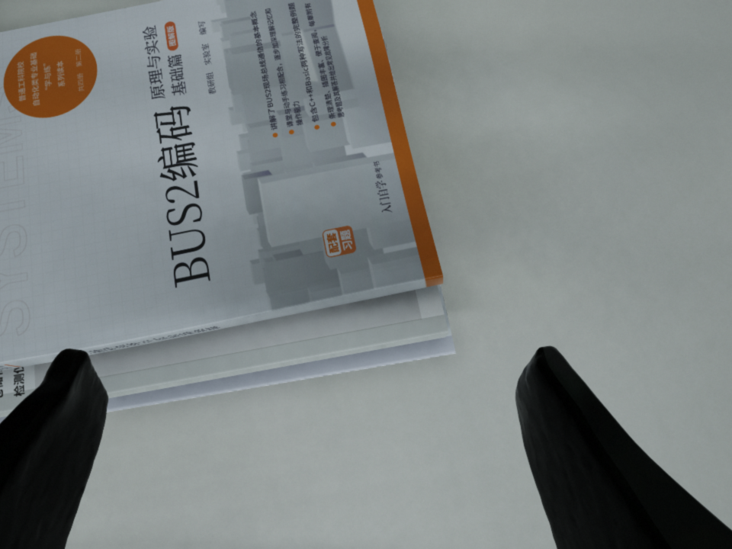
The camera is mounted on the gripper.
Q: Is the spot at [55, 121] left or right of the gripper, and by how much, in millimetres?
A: 134 left
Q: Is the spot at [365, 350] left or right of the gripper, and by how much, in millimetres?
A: 26 right
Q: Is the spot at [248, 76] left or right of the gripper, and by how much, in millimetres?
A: 33 left
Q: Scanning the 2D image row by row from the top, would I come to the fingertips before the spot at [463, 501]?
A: yes
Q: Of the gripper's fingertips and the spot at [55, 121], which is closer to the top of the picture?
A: the spot at [55, 121]
